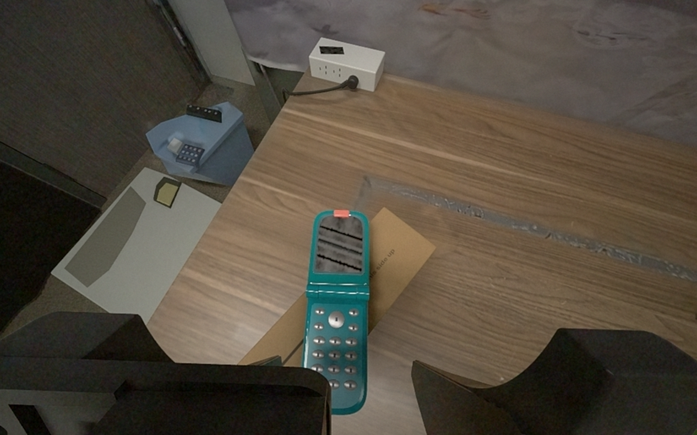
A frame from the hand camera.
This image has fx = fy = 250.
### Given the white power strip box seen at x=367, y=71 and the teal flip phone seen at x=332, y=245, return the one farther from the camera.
It would be the white power strip box.

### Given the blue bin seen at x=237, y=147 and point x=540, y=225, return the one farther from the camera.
It would be the blue bin seen at x=237, y=147.

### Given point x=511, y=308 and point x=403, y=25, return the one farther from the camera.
It would be point x=403, y=25.

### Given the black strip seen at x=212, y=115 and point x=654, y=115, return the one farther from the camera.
It would be the black strip seen at x=212, y=115.

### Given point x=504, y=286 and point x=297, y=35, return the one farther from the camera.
It would be point x=297, y=35.

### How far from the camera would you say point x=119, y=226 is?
That's 1.084 m.

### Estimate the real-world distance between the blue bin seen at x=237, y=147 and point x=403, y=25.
Approximately 1.020 m.

